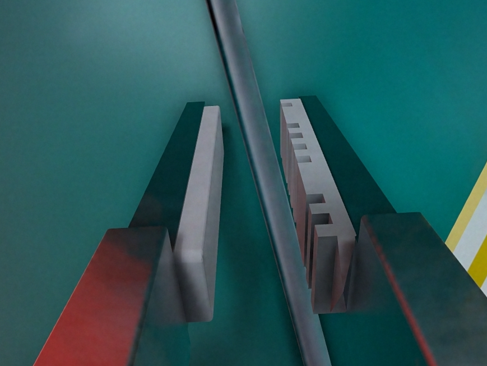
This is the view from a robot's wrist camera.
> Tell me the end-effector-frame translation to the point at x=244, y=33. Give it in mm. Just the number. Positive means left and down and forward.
(1, -16, 14)
